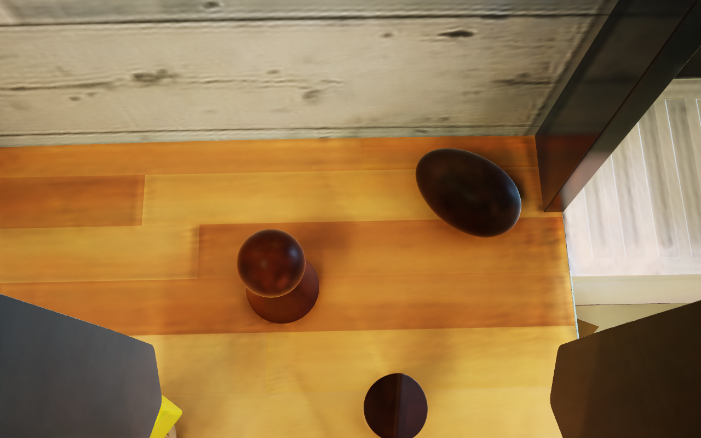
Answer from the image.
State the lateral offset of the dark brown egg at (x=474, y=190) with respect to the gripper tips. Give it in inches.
2.4 inches right.
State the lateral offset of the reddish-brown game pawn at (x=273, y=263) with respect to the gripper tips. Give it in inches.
1.3 inches left.
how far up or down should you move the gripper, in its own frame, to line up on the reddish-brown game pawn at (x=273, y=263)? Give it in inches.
You'd move 3.0 inches down.
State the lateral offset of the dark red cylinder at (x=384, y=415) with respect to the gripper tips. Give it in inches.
0.5 inches right.
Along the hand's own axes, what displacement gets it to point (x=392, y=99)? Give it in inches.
It's 0.8 inches right, 1.1 inches down and 9.8 inches forward.
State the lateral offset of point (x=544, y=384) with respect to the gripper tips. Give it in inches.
3.9 inches right.
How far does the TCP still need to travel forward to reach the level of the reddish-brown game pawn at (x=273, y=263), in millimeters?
169 millimeters more.
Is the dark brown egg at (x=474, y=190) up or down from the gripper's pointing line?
The gripper should go down.
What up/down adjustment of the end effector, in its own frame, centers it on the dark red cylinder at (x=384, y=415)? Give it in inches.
It's 4.8 inches down.
